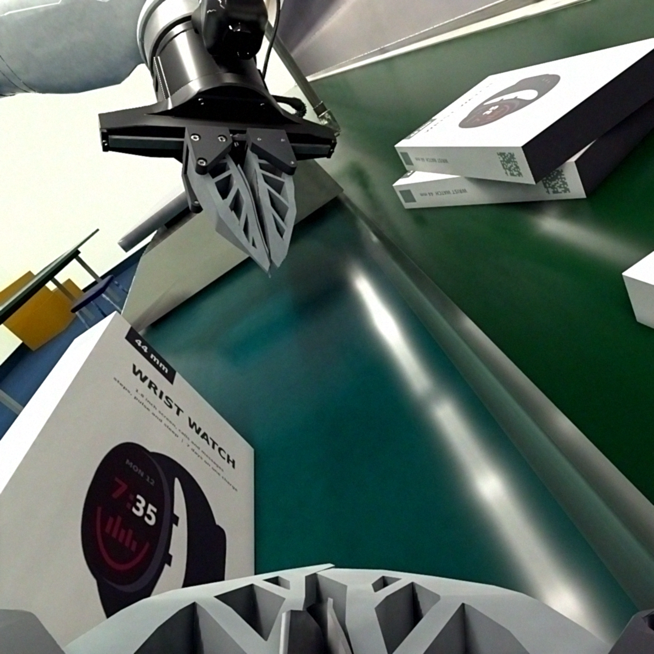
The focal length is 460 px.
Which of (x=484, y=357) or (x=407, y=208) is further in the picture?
(x=407, y=208)

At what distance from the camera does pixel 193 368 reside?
0.377 metres

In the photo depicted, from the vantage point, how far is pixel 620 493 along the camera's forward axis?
0.426 ft

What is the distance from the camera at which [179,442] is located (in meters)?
0.184

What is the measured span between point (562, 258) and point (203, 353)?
0.281 metres

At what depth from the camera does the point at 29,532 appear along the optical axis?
108 millimetres

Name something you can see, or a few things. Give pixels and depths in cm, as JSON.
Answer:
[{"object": "watch box", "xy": [526, 115], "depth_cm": 26.7}]

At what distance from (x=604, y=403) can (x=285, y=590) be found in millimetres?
138

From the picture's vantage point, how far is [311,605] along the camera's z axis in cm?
7.1

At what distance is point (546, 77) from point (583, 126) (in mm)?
78

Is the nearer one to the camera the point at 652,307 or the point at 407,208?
the point at 652,307

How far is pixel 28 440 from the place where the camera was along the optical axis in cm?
12.5

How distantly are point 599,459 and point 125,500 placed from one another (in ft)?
0.475

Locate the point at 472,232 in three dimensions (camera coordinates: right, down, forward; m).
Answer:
(0.093, -0.060, 0.296)

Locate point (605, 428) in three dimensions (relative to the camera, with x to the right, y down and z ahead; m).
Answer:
(0.090, 0.033, 0.149)

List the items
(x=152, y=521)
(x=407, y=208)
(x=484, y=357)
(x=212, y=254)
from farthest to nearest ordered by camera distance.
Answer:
(x=212, y=254) → (x=407, y=208) → (x=484, y=357) → (x=152, y=521)

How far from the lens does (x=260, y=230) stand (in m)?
0.260

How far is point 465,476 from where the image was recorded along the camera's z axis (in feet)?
0.526
